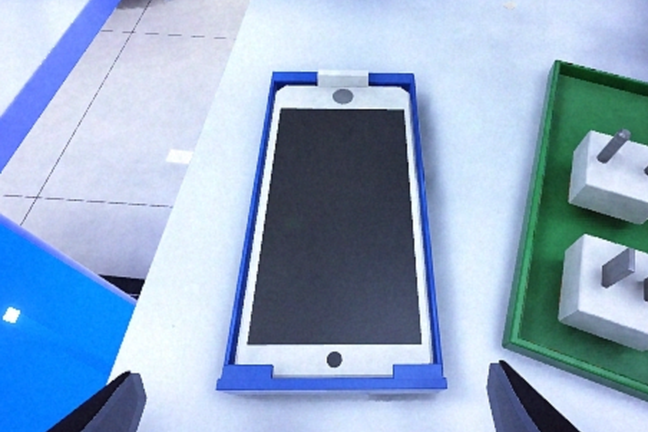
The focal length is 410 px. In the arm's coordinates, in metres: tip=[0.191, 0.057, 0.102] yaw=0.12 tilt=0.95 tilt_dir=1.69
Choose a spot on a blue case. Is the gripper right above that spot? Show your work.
Blue case: at (248, 381)
Spot straight below the gripper: (328, 396)
Error right in the image ≈ -0.021 m
Error up in the image ≈ 0.004 m
Image right, in the arm's axes = (cos(yaw), sin(yaw)) = (cos(0.12), sin(0.12)) = (0.993, 0.120)
Image up, in the arm's axes = (-sin(yaw), cos(yaw)) = (-0.120, 0.993)
Move = error right × image right + error up × image up = -0.021 × (0.993, 0.120) + 0.004 × (-0.120, 0.993) = (-0.021, 0.001) m
Target = tip + move = (0.191, 0.057) + (-0.021, 0.001) = (0.170, 0.058) m
Length of the move = √((-0.021)² + 0.001²) = 0.021 m
Lined up (within 0.02 m)? 0.021 ≥ 0.02, so no
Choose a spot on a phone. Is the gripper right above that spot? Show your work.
Phone: at (361, 187)
Spot straight below the gripper: (328, 396)
Error right in the image ≈ 0.012 m
Error up in the image ≈ 0.067 m
Image right, in the arm's axes = (cos(yaw), sin(yaw)) = (cos(0.12), sin(0.12)) = (0.993, 0.120)
Image up, in the arm's axes = (-sin(yaw), cos(yaw)) = (-0.120, 0.993)
Move = error right × image right + error up × image up = 0.012 × (0.993, 0.120) + 0.067 × (-0.120, 0.993) = (0.004, 0.068) m
Target = tip + move = (0.191, 0.057) + (0.004, 0.068) = (0.195, 0.125) m
Length of the move = √(0.004² + 0.068²) = 0.068 m
Lined up (within 0.02 m)? 0.068 ≥ 0.02, so no
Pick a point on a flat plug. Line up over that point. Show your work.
Flat plug: at (637, 313)
Spot straight below the gripper: (328, 396)
Error right in the image ≈ 0.089 m
Error up in the image ≈ 0.017 m
Image right, in the arm's axes = (cos(yaw), sin(yaw)) = (cos(0.12), sin(0.12)) = (0.993, 0.120)
Image up, in the arm's axes = (-sin(yaw), cos(yaw)) = (-0.120, 0.993)
Move = error right × image right + error up × image up = 0.089 × (0.993, 0.120) + 0.017 × (-0.120, 0.993) = (0.086, 0.028) m
Target = tip + move = (0.191, 0.057) + (0.086, 0.028) = (0.277, 0.085) m
Length of the move = √(0.086² + 0.028²) = 0.090 m
Lined up already (within 0.02 m)? 0.090 ≥ 0.02, so no
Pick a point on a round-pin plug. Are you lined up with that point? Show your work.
Round-pin plug: at (604, 174)
Spot straight below the gripper: (328, 396)
Error right in the image ≈ 0.095 m
Error up in the image ≈ 0.064 m
Image right, in the arm's axes = (cos(yaw), sin(yaw)) = (cos(0.12), sin(0.12)) = (0.993, 0.120)
Image up, in the arm's axes = (-sin(yaw), cos(yaw)) = (-0.120, 0.993)
Move = error right × image right + error up × image up = 0.095 × (0.993, 0.120) + 0.064 × (-0.120, 0.993) = (0.087, 0.075) m
Target = tip + move = (0.191, 0.057) + (0.087, 0.075) = (0.278, 0.132) m
Length of the move = √(0.087² + 0.075²) = 0.115 m
Lined up (within 0.02 m)? 0.115 ≥ 0.02, so no
